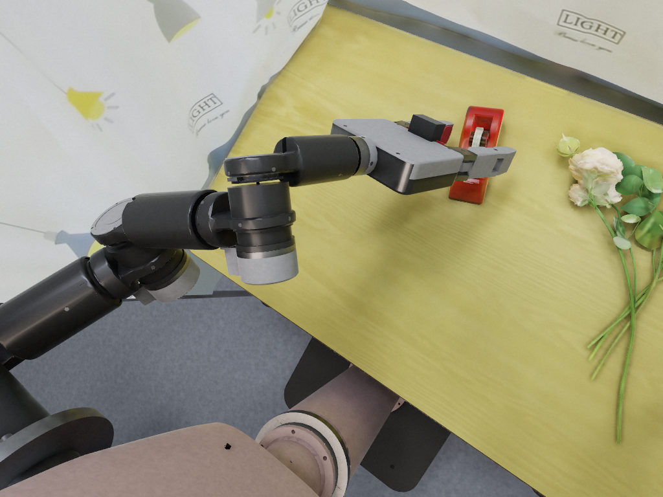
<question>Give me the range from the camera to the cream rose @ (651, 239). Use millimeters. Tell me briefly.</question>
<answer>It's roughly 619 mm from the lens.</answer>
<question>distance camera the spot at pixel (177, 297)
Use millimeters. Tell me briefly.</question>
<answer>The camera is 570 mm from the spot at pixel (177, 297).</answer>
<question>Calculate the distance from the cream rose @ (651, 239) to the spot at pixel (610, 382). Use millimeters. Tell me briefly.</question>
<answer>Estimated: 229 mm.</answer>
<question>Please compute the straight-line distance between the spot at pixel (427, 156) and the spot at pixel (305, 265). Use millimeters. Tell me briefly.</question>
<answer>Just about 399 mm.</answer>
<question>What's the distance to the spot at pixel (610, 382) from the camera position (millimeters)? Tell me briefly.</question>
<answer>The depth is 634 mm.</answer>
